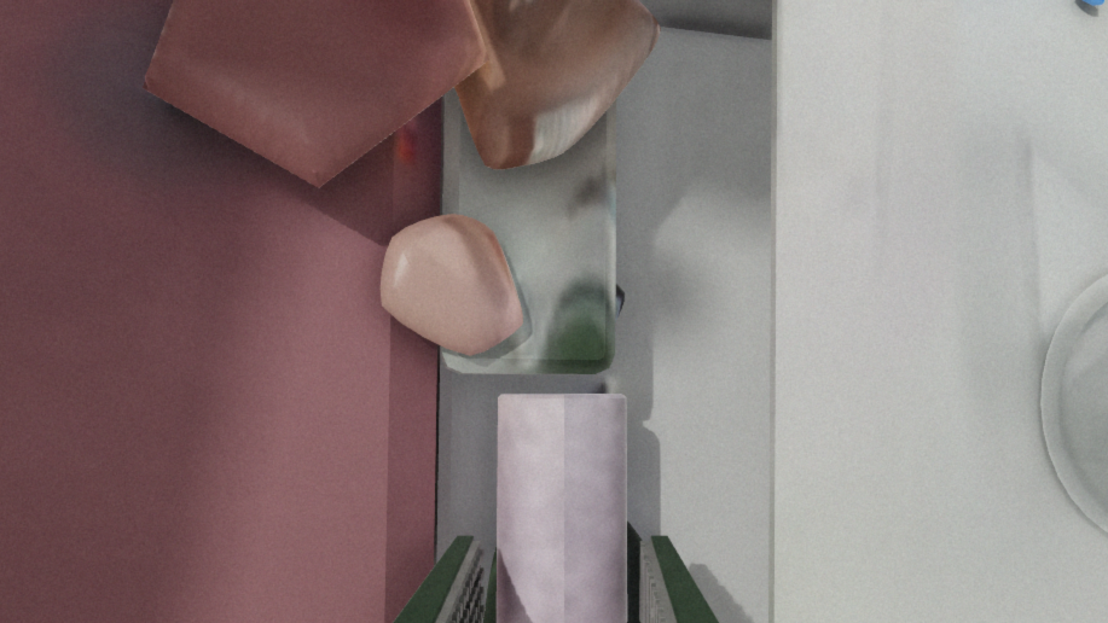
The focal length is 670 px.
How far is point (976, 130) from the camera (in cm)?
16.2
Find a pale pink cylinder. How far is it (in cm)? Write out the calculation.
Position in the image: (587, 454)
Endpoints: (496, 544), (626, 544)
Span in the image = 626 − 496 = 130 px
Real span ≈ 3.7 cm
Depth = focal length × real span / span in the image = 670 × 3.7 / 130 = 19.1 cm
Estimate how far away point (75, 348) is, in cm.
15.8
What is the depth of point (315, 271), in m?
0.170
